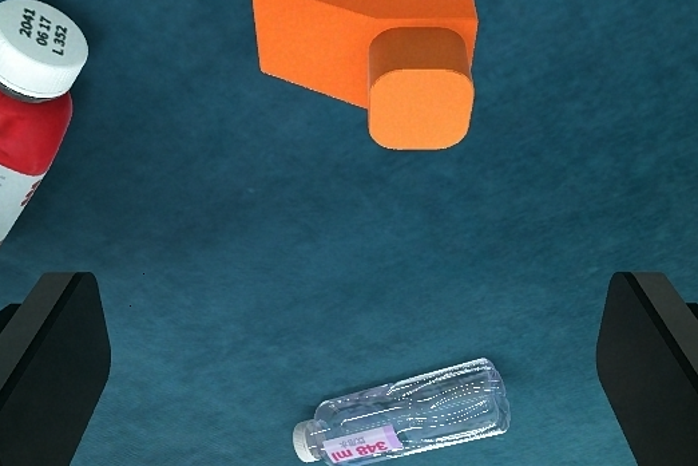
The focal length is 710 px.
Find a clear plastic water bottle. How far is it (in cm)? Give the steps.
Pixel: (360, 419)
Edge pixels: (307, 441), (505, 392)
Apparent size = sqrt((505 - 307)^2 + (441 - 392)^2) = 204 px
Real size ≈ 17.0 cm
Depth = focal length * real size / apparent size = 710 * 17.0 / 204 = 59.2 cm
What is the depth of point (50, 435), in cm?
9.9
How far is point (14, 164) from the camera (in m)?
0.320
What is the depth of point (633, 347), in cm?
10.8
